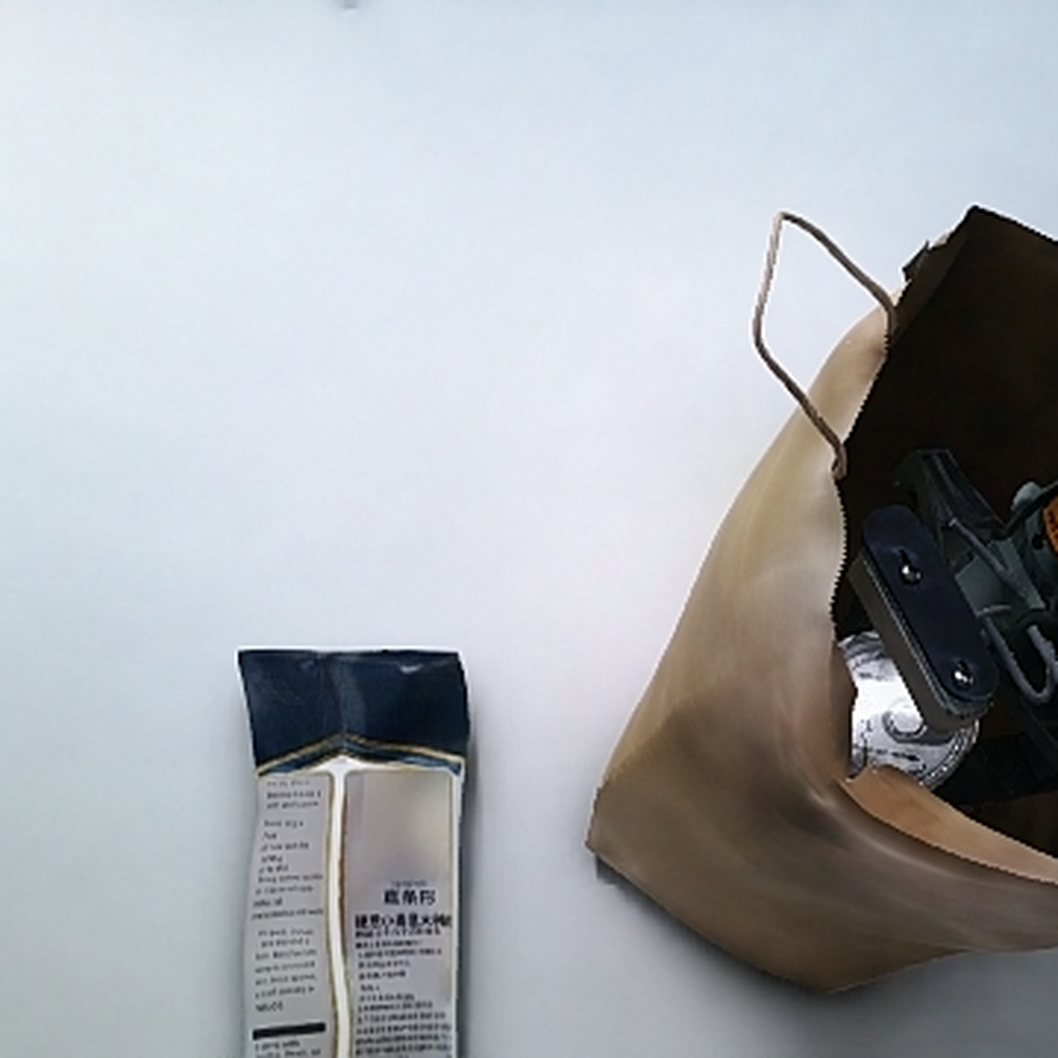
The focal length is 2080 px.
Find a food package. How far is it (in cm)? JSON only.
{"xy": [368, 891], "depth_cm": 87.5}
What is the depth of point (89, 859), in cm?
88.3
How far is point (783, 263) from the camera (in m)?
1.083
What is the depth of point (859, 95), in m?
1.139
